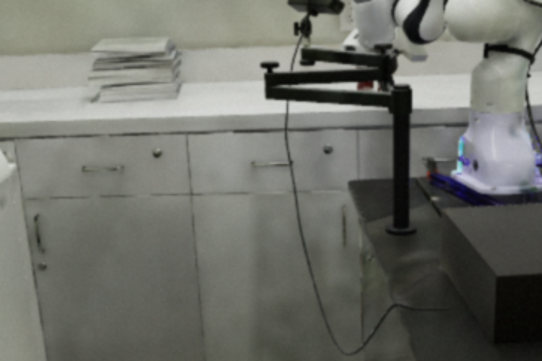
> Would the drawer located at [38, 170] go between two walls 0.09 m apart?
no
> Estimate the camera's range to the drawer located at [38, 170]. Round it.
2.4 m
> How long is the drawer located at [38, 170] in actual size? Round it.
0.5 m
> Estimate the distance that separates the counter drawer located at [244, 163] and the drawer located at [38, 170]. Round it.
0.5 m
